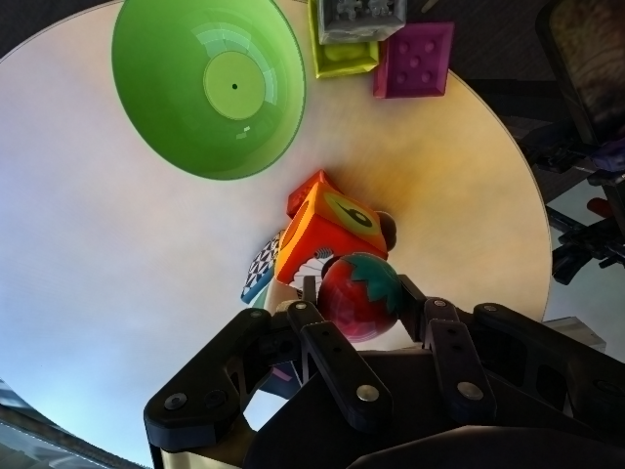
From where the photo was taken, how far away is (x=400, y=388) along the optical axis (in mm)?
82

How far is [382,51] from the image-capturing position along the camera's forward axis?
11.01 inches

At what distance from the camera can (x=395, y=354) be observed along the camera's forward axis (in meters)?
0.097

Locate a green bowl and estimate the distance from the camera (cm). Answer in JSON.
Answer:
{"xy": [223, 59], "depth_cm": 29.3}

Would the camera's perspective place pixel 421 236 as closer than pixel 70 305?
Yes

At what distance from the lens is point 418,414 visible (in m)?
0.073

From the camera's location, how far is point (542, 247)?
397mm

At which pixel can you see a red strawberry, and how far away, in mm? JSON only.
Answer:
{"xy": [364, 309], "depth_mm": 140}

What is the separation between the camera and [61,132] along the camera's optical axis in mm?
326

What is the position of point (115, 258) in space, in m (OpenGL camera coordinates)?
(-0.270, -0.033, -0.401)

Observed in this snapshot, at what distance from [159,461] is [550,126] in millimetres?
582

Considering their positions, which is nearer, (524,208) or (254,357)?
(254,357)

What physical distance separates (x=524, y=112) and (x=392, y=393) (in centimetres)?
93.0

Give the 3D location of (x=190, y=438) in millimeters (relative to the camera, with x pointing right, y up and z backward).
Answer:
(-30, -49, -71)

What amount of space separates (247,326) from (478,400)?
0.248 feet

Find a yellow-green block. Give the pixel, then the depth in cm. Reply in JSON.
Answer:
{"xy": [345, 63], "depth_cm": 25.2}

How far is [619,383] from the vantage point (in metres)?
0.078

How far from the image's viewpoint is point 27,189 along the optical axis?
1.167 feet

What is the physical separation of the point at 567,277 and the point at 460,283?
24.7cm

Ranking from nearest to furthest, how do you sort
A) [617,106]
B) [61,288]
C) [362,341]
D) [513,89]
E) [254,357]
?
[254,357]
[362,341]
[617,106]
[61,288]
[513,89]
